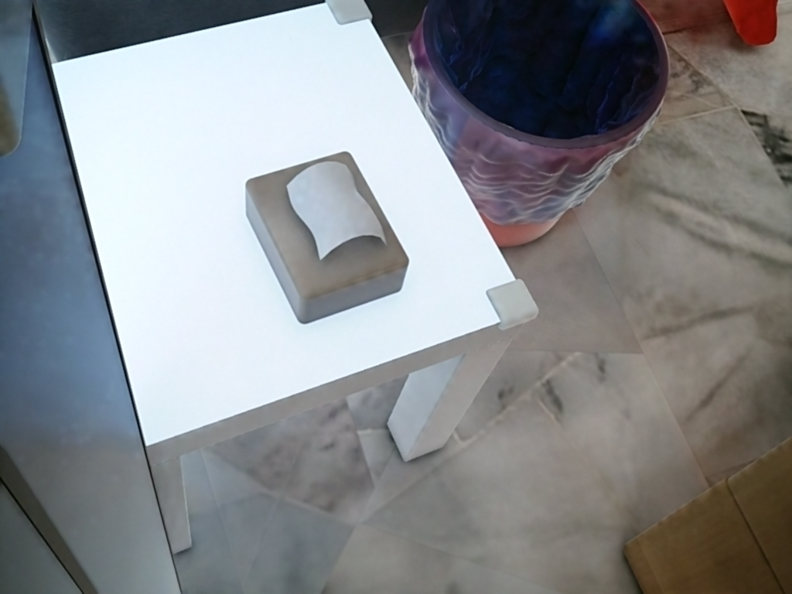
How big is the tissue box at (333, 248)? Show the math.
True size ≈ 11.8 cm
Opposite edges: (292, 165), (361, 305)
Apparent size = √((361 - 292)² + (305 - 165)²) = 156 px
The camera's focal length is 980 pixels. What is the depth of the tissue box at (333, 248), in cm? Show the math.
Distance from the camera = focal length × true size / apparent size = 980 × 11.8 / 156 = 74.1 cm
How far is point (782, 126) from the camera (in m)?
1.365
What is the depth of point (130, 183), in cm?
77.6
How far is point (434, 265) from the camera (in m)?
0.783
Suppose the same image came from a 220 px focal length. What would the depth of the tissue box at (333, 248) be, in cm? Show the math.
Distance from the camera = focal length × true size / apparent size = 220 × 11.8 / 156 = 16.6 cm
